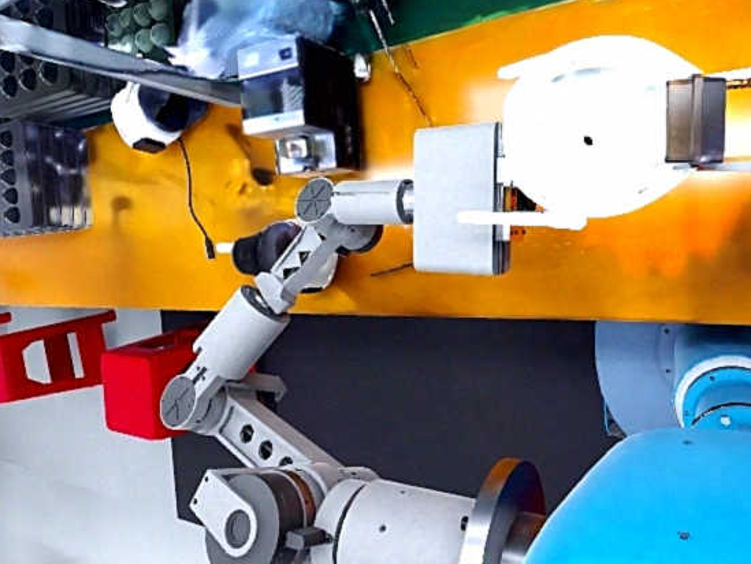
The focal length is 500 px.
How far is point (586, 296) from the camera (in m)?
0.682
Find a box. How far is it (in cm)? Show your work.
Location: (313, 117)
Edge pixels: (294, 33), (304, 177)
Size in pixels = sqrt((304 - 294)**2 + (177 - 33)**2) = 144 px
Physical size ~ 21.4 cm
Depth = focal length * physical size / size in pixels = 500 * 21.4 / 144 = 74.3 cm
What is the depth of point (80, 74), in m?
1.028
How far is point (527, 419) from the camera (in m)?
1.527
